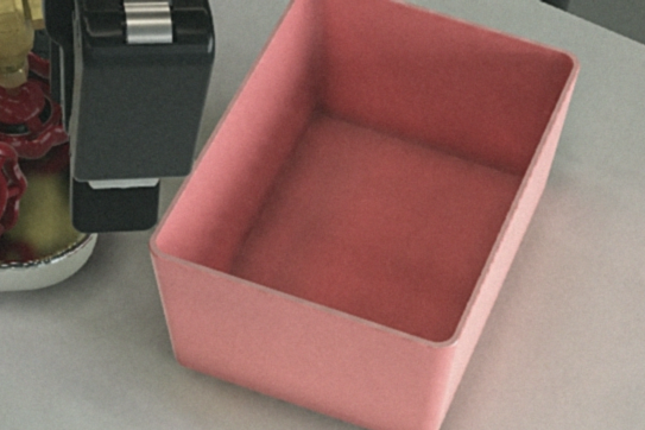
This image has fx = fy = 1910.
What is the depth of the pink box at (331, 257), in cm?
69.2
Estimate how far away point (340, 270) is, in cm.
68.6
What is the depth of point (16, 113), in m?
0.70
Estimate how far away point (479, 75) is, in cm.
68.8
